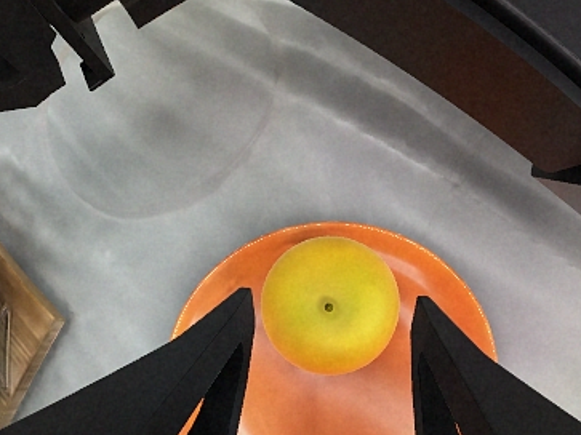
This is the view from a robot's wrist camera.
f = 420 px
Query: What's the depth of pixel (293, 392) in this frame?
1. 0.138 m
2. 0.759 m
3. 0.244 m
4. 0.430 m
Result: 3
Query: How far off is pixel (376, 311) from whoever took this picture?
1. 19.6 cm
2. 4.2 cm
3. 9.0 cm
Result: 1
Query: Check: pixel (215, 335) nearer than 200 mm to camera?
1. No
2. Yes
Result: 2
